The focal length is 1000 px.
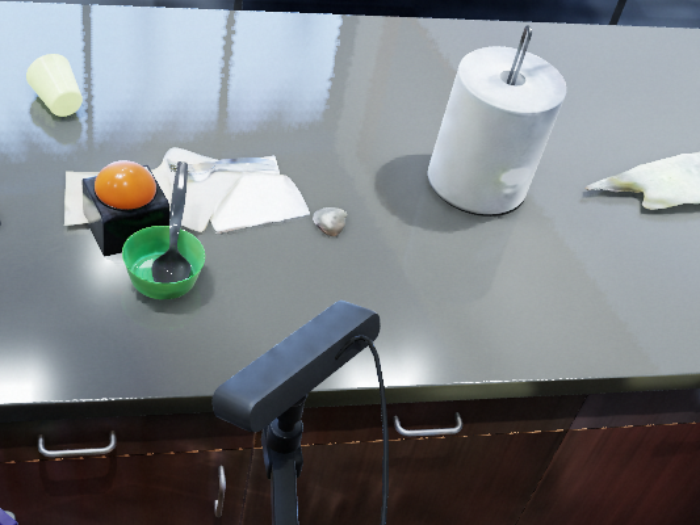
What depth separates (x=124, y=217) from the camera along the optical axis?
56.28 inches

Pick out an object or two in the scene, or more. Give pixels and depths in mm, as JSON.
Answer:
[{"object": "paper towel roll", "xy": [474, 177], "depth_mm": 1628}, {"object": "cabinet door", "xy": [691, 492], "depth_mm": 1825}]

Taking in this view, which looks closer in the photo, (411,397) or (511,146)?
(411,397)

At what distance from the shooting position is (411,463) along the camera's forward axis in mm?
1575

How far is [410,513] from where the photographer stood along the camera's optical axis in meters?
1.689

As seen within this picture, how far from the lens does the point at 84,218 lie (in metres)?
1.504

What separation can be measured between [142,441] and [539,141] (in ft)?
2.516

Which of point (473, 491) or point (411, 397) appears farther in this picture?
point (473, 491)

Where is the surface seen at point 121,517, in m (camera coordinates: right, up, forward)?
(-0.358, -0.400, 1.530)

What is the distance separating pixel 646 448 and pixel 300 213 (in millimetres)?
702

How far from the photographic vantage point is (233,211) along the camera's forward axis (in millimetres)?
1578

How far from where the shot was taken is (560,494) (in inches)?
68.37

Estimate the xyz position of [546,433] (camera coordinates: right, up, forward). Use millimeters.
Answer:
(313, -273, 1585)

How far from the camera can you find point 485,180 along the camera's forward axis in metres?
1.627

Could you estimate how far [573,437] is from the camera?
1609 mm

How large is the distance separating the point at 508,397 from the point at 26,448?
0.689 meters

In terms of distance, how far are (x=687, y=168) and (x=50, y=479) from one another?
3.989 ft
